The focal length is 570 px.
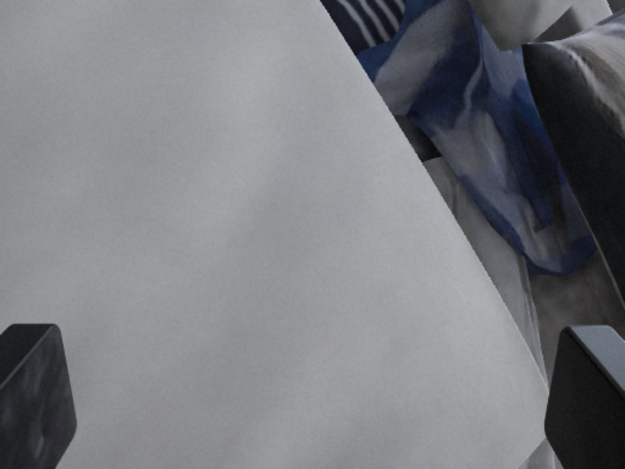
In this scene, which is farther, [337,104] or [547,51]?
[547,51]

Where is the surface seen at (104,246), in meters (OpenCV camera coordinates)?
(-0.089, 0.005, 0.245)

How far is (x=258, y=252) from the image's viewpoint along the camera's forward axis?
0.280 m

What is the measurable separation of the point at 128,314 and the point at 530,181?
0.425 metres

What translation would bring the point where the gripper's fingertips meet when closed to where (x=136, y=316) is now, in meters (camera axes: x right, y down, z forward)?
(-0.075, 0.015, 0.143)

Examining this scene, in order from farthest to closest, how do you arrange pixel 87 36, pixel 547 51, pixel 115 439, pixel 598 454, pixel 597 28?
pixel 597 28
pixel 547 51
pixel 87 36
pixel 115 439
pixel 598 454

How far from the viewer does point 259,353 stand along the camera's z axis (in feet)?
0.891

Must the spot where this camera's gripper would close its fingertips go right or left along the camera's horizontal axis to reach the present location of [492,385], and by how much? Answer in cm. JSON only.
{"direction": "right", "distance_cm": 11.3}

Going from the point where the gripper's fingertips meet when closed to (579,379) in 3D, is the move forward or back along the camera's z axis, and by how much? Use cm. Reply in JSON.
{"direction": "back", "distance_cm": 2.0}

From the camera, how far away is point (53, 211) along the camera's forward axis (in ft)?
0.779

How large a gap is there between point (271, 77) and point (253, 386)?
160 millimetres

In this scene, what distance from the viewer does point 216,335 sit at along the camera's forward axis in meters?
0.262

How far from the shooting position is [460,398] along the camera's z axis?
1.108ft

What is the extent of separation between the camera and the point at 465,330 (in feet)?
1.149

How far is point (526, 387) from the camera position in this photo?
1.241 ft

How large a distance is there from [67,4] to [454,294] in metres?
0.260

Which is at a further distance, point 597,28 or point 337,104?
point 597,28

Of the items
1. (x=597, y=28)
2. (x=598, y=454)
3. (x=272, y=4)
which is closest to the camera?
(x=598, y=454)

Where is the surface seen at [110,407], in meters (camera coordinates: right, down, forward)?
(-0.083, 0.071, 0.236)

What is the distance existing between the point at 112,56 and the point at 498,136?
0.362 meters

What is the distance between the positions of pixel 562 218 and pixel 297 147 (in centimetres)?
37.5

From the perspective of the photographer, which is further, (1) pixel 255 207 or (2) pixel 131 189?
(1) pixel 255 207

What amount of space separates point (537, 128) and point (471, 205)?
134 mm

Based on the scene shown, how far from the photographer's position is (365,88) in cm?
35.5

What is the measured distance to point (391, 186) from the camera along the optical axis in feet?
1.115

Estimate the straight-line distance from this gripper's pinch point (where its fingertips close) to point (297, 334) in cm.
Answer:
18.3

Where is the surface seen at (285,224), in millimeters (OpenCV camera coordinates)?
(-14, -5, 291)
